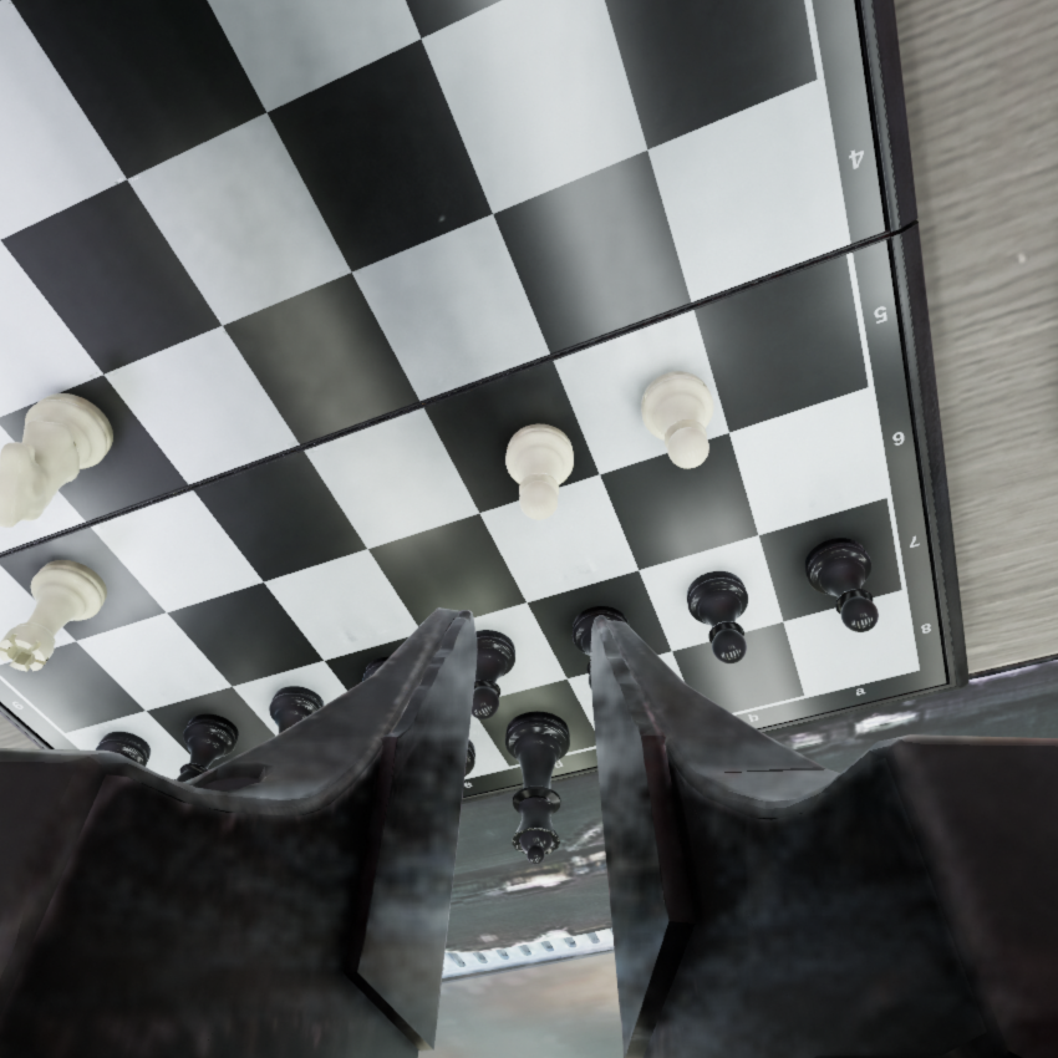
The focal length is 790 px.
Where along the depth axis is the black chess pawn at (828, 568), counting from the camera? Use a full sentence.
In camera coordinates, the black chess pawn at (828, 568) has a depth of 19.8 centimetres.
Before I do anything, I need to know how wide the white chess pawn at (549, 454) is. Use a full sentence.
A grasp on the white chess pawn at (549, 454) requires a jaw opening of about 1.5 centimetres.
